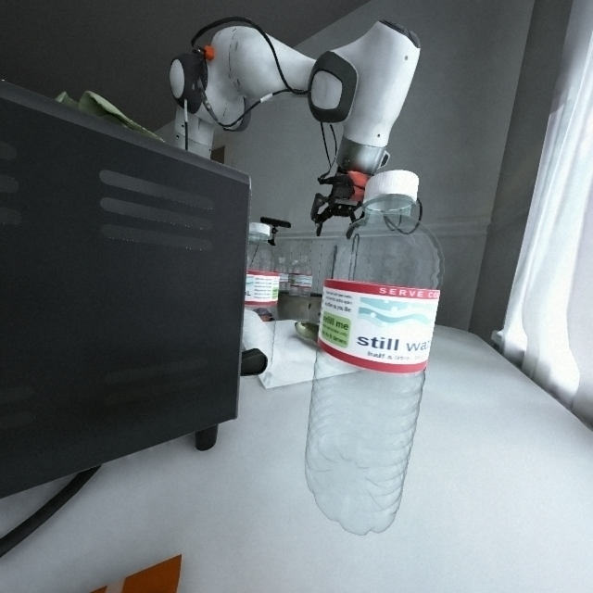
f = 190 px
### Which one is less deep in the scene, the black cord at <22, 529> or the spot at <273, 434>?
black cord at <22, 529>

### Depth to the spot at <447, 542>, please. (Unit: meters) Number only.
0.108

### Please compare the spot at <509, 446> and the spot at <414, 311> and say which is nearer to the camera.
spot at <414, 311>

### I want to know how far the spot at <327, 560> is from the camera. (Unit: meters) Number only.
0.097

### What's the camera depth reading for the spot at <239, 343> in meters? Number only.
0.143

### Has the spot at <116, 145> got more than 0.2 m of space between it and the camera? (yes/no)
No

